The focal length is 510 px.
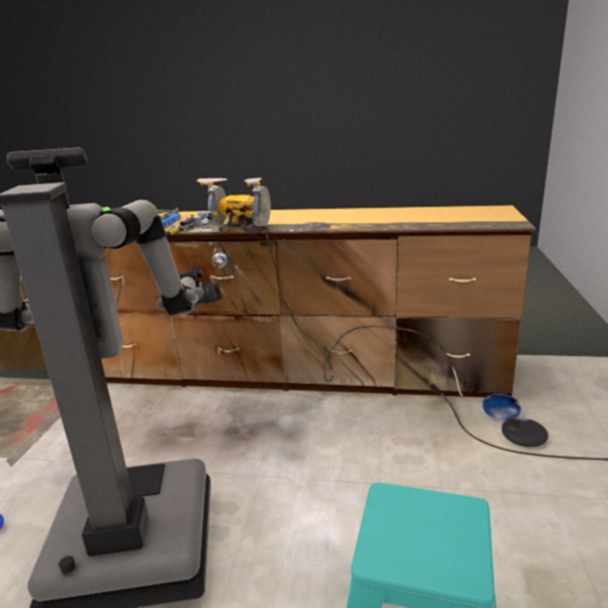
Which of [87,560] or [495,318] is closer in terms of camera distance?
[87,560]

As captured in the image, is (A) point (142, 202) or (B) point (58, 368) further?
(A) point (142, 202)

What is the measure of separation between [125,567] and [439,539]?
88.0 cm

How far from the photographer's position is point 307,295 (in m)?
2.331

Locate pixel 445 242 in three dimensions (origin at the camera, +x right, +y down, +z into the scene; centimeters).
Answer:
(59.0, -25.6, 214.7)

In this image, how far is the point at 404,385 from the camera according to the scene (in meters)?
2.429

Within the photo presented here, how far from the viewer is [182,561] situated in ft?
4.762

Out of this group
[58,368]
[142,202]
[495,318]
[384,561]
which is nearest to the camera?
[384,561]

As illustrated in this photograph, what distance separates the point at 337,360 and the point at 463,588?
144.3 centimetres

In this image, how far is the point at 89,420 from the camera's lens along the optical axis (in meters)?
1.322

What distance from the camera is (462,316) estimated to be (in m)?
2.256

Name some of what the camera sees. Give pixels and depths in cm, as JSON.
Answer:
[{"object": "bench grinder", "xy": [258, 212], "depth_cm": 220.5}, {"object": "drawer", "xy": [199, 354], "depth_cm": 254.0}, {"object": "dark grey oval disc", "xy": [529, 433], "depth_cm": 210.9}, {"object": "blue oval disc", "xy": [512, 409], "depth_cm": 223.4}]

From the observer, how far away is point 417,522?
46.98 inches

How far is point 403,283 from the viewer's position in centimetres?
224.1

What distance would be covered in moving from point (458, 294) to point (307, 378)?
0.816 metres

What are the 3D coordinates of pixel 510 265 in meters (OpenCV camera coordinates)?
(0.861, -0.160, 2.140)

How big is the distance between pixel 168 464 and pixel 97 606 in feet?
1.588

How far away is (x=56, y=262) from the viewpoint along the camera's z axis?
1.160 metres
